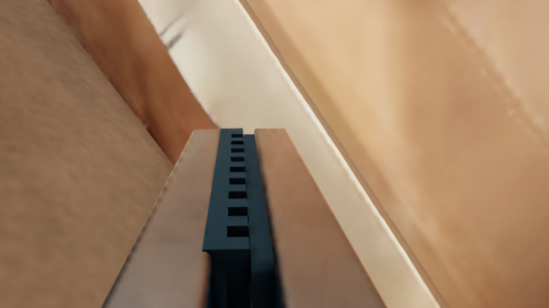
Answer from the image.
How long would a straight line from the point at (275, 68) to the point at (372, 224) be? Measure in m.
0.089 m
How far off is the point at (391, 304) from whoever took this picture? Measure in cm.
17.7 cm
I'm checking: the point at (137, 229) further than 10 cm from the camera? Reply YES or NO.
YES
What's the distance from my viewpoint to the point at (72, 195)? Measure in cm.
16.5 cm
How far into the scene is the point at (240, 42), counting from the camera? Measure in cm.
20.2 cm
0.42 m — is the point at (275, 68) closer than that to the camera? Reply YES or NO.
YES
